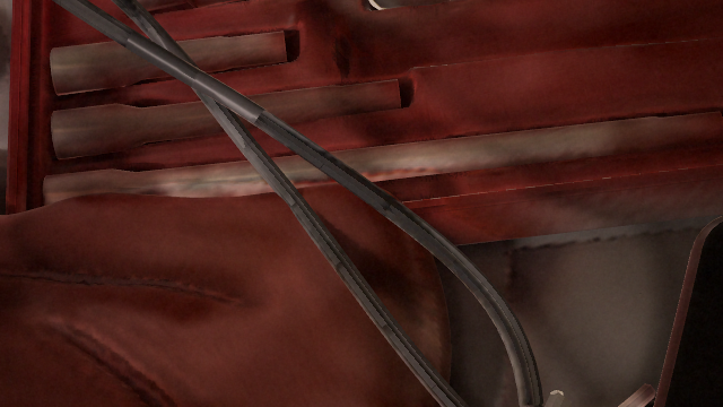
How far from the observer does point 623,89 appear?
13.92 inches

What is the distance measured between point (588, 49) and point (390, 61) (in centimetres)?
4.3

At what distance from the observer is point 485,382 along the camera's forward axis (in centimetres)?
33.6

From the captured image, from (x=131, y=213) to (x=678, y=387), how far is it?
0.109 meters

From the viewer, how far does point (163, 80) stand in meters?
0.370

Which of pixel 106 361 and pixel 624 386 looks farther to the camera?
pixel 624 386

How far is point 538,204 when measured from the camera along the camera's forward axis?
13.35 inches

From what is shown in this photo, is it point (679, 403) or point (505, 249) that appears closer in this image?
point (679, 403)

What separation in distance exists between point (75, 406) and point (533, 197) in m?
0.102

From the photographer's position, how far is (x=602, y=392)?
1.093ft

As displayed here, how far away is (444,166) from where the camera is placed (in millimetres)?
345

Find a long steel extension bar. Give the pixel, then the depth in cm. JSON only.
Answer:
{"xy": [539, 149], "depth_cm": 34.4}

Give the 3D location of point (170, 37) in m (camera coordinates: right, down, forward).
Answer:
(-0.038, -0.033, 0.328)

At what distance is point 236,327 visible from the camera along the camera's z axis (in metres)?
0.311

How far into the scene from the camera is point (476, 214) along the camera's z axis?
0.340 metres

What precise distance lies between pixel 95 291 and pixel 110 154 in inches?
1.82

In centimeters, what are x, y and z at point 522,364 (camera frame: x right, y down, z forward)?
(2.9, 2.9, 30.0)
